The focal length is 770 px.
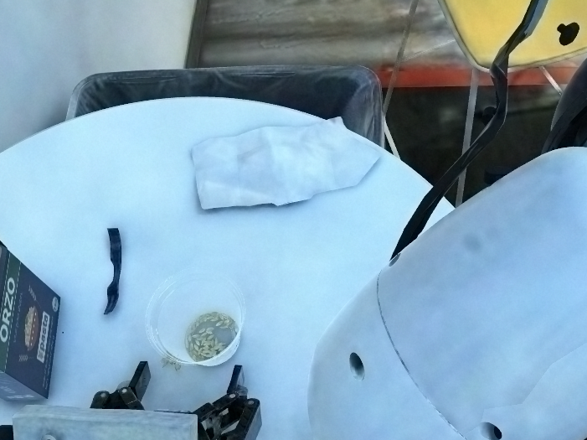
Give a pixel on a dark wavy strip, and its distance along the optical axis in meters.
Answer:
(115, 250), 0.828 meters

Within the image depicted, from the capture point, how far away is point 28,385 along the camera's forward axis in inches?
28.70

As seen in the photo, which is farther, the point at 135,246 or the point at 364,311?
the point at 135,246

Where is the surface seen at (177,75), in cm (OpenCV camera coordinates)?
(-19.9, -24.7, 131.5)

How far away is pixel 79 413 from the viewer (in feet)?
1.81

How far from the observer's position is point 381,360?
1.018ft

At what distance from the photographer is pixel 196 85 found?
1.33m

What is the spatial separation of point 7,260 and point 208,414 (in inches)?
9.21

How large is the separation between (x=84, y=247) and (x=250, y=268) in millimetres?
187

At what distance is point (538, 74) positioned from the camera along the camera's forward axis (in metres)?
2.11

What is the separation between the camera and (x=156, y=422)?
0.54 metres

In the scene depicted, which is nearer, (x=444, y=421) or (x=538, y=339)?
(x=538, y=339)

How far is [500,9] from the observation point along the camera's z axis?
49.96 inches

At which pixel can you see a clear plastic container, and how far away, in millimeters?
(167, 316), 744 millimeters

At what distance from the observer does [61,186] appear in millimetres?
879

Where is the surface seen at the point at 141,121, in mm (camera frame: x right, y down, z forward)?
(-178, -115, 905)

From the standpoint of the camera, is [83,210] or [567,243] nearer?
[567,243]

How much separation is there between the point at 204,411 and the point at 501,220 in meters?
0.43

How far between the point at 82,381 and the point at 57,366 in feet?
0.11
